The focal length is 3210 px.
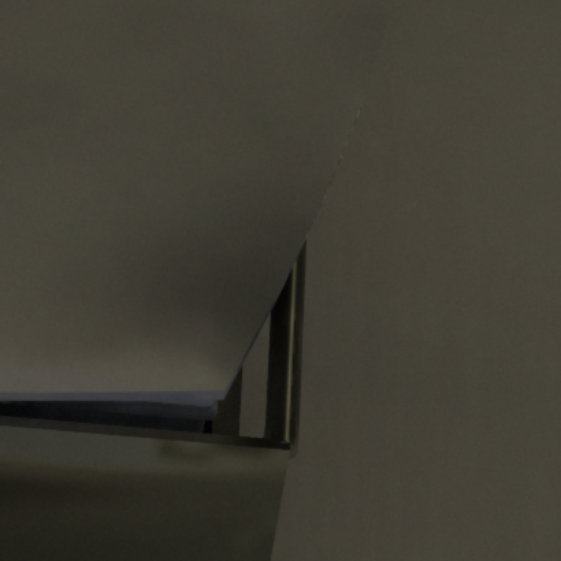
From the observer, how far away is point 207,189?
42.5 cm

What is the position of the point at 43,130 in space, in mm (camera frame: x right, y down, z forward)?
(-31, -20, 425)

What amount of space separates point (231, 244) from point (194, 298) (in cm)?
1.0

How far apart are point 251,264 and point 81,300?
0.02m

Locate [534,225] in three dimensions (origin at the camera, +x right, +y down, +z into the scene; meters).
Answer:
(0.046, -0.010, 0.586)

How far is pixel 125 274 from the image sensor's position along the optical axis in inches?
16.37

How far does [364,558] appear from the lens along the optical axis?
0.54m

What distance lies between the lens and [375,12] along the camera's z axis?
446 millimetres

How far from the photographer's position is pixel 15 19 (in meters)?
0.43

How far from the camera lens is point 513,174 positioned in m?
0.59

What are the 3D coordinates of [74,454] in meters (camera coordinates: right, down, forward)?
(-0.026, 0.022, 0.410)

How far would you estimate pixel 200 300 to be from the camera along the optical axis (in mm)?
415

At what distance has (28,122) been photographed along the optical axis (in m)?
0.43

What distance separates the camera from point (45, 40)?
0.43 metres
